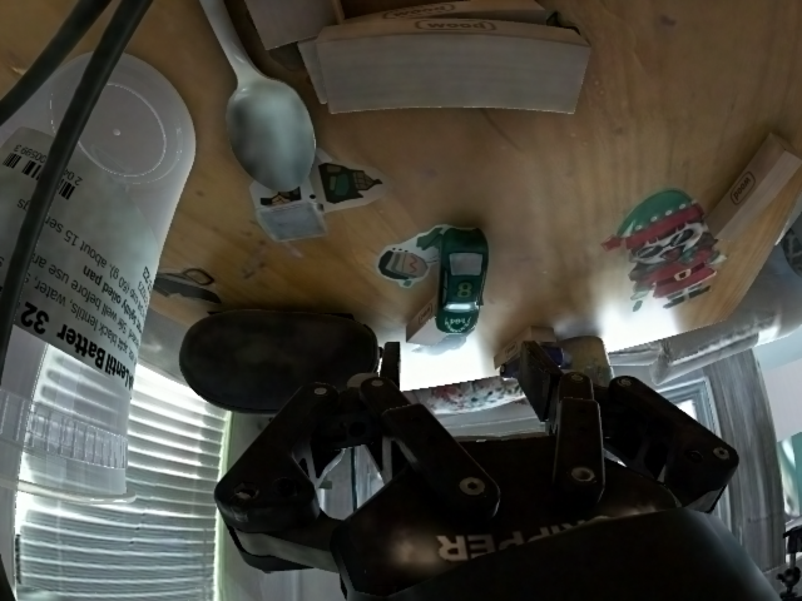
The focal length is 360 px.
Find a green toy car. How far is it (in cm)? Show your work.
Pixel: (459, 296)
Endpoints: (437, 279), (484, 282)
Apparent span = √((484 - 437)² + (282 - 279)²) = 47 px
Physical span ≈ 2.6 cm
Depth = focal length × physical span / apparent span = 360 × 2.6 / 47 = 19.9 cm
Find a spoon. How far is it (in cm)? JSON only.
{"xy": [280, 140], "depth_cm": 12.9}
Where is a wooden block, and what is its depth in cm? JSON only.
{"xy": [451, 71], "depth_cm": 8.6}
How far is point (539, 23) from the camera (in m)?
0.08
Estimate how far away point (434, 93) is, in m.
0.09
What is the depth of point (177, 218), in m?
0.17
